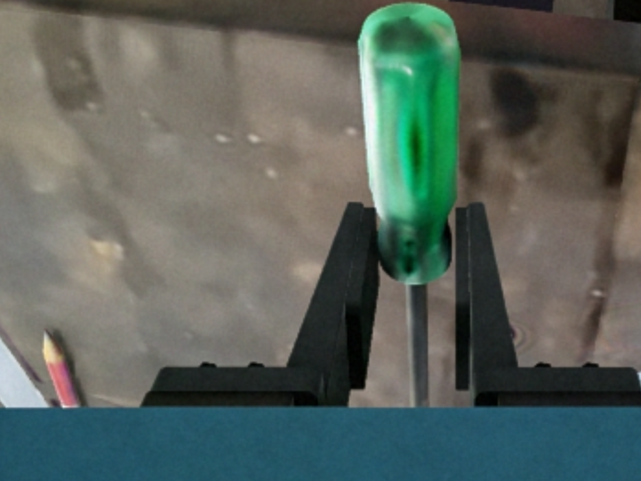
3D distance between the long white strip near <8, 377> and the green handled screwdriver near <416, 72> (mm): 298
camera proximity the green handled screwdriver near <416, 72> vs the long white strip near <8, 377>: green handled screwdriver
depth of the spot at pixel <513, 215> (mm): 253
